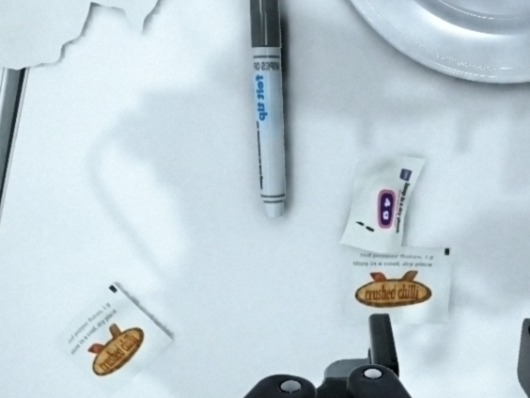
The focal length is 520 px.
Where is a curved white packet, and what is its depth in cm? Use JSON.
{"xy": [373, 186], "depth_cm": 27.7}
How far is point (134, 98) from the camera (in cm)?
28.0
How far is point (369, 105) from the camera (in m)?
0.275
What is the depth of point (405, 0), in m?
0.254
